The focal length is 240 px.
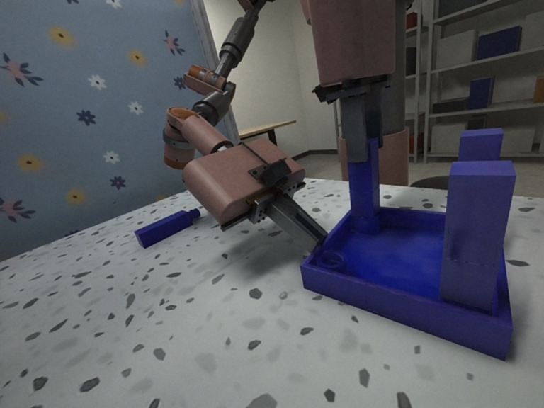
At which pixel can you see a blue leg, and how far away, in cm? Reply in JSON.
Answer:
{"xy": [465, 255], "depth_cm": 16.2}

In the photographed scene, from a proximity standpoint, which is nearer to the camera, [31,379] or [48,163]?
[31,379]

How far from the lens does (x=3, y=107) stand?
522 mm

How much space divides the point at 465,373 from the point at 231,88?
0.687 metres

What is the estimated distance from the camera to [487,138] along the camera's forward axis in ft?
0.706

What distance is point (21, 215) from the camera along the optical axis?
0.565m

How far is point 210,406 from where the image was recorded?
0.574 feet

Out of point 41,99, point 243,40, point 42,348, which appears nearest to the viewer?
point 42,348

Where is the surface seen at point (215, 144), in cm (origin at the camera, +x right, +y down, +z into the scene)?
(-7.8, -8.3, 32.9)

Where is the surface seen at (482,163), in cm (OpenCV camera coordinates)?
(13.7, -2.6, 15.5)

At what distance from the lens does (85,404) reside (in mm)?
195

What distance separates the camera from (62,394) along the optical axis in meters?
0.206

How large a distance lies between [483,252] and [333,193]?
355mm

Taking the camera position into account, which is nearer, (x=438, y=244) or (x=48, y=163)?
(x=438, y=244)

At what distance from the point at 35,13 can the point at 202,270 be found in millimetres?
704

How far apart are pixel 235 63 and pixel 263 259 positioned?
62.7cm

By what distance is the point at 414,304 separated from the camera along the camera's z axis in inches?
7.48

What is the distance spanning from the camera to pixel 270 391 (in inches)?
6.96
